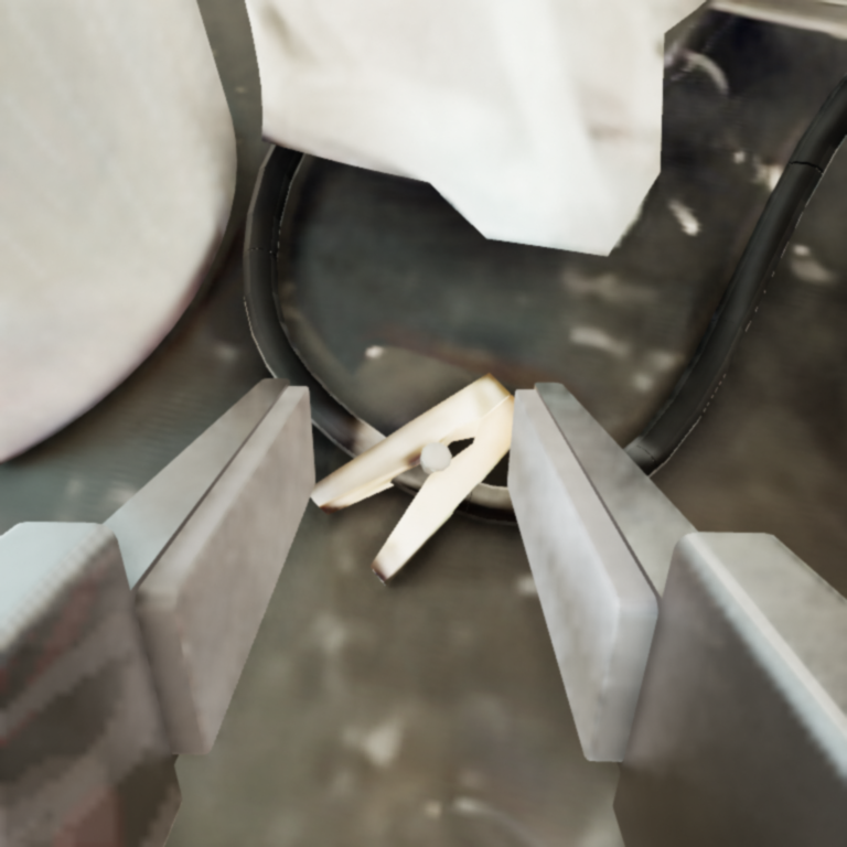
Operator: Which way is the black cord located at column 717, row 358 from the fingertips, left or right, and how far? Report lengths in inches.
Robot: right: 2.4 inches
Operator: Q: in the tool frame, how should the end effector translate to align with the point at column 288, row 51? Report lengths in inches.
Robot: left: 0.8 inches, up: 2.2 inches
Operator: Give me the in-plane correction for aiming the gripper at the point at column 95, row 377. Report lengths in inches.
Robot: left: 2.4 inches, up: 0.1 inches
